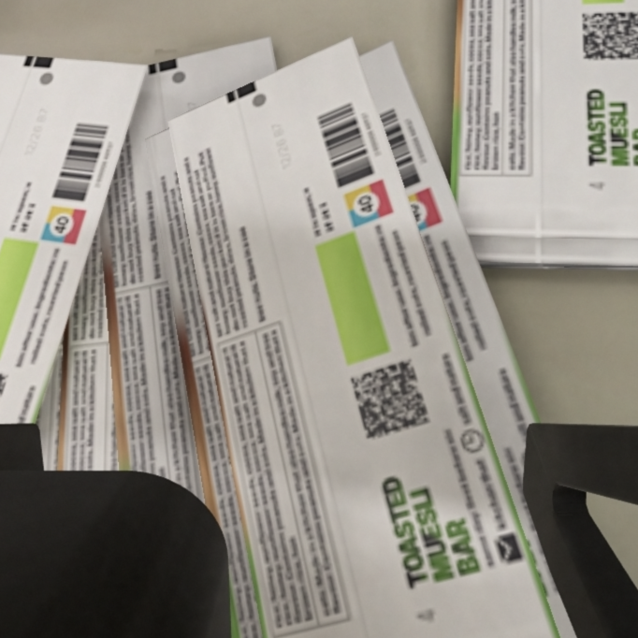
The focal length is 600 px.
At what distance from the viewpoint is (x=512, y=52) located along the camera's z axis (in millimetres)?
216

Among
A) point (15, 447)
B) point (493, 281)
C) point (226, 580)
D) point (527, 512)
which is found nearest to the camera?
point (226, 580)

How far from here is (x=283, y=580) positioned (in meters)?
0.17

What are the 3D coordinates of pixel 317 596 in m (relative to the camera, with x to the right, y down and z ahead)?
(0.000, 0.078, 0.169)

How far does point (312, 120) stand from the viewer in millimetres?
217

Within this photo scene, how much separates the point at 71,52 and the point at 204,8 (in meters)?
0.06

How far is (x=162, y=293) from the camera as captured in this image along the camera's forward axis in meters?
0.22

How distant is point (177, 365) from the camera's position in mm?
213

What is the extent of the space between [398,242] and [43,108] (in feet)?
0.48

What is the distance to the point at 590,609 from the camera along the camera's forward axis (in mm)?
88

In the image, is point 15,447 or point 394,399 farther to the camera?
point 394,399

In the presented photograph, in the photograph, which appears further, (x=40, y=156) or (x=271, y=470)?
(x=40, y=156)

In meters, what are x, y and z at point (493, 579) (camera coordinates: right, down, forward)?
(0.045, 0.068, 0.156)

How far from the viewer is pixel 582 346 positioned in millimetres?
200

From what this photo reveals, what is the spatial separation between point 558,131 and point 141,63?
0.17m

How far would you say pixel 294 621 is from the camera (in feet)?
0.56

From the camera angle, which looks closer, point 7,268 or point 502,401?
point 502,401

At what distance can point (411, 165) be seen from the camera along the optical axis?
0.654ft

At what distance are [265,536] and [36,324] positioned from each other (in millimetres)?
105

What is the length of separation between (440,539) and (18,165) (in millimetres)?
196

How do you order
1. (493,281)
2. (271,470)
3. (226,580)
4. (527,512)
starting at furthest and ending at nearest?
(493,281) → (271,470) → (527,512) → (226,580)

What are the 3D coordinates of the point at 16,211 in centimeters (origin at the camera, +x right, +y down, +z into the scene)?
(-10.9, -3.9, 22.0)

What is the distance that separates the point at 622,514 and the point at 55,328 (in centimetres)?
19.1
